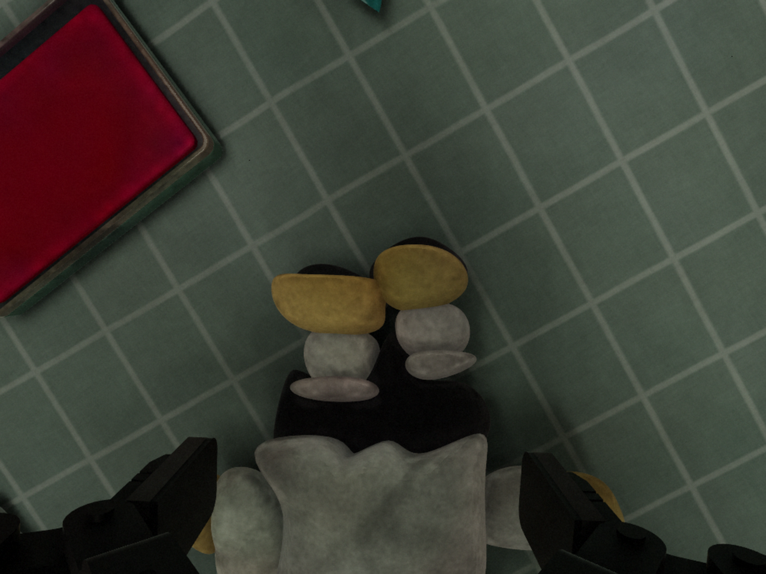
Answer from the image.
[INFO] the spot at pixel (298, 350) or the spot at pixel (723, 421) nearest fingertips: the spot at pixel (298, 350)
[INFO] EE-frame delta to the spot at pixel (176, 386): left: 0.088 m, up: 0.001 m and forward: 0.078 m
